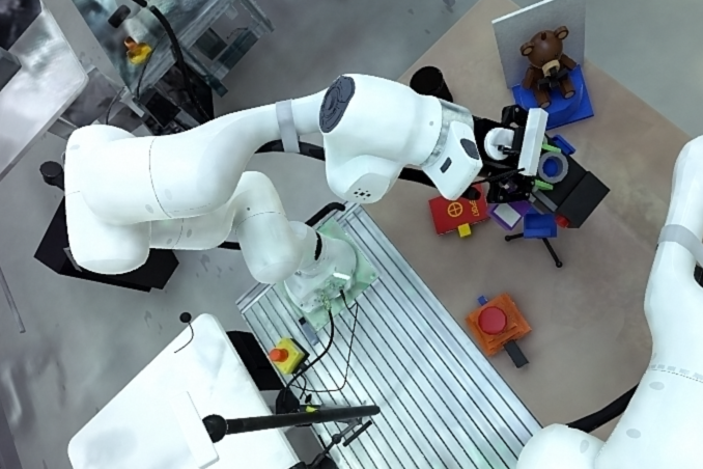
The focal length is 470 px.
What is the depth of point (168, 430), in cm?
132.0
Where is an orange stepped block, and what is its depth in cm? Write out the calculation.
Position in the image: (497, 325)
Endpoints: (479, 297), (524, 366)
Size in pixels = sqrt((524 - 479)^2 + (366 - 297)^2) = 82 px
Real size: about 16.8 cm
Depth = focal length * real size / size in pixels = 470 * 16.8 / 82 = 96.3 cm
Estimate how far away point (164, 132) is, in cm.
182.1
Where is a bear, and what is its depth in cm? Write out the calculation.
Position in the image: (539, 49)
Endpoints: (525, 73), (575, 62)
Size in pixels = sqrt((575 - 525)^2 + (73 - 62)^2) = 51 px
Real size: about 9.9 cm
Depth = focal length * real size / size in pixels = 470 * 9.9 / 51 = 91.2 cm
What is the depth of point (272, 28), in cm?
178.7
